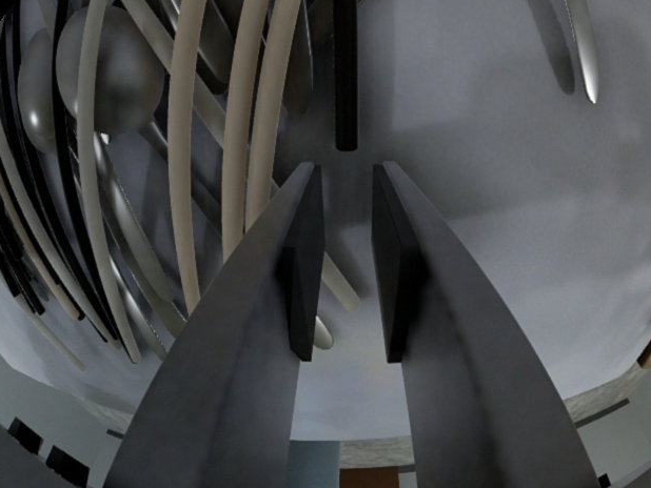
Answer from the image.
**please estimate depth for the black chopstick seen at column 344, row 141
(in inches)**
3.1 inches

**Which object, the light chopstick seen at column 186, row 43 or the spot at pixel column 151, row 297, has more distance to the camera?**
the spot at pixel column 151, row 297

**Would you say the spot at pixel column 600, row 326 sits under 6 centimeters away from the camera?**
no

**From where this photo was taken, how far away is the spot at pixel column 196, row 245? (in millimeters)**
114 millimeters

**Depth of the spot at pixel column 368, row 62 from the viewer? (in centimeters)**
7.7 centimeters

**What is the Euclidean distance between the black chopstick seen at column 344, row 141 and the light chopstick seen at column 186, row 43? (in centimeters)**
5.3 centimeters

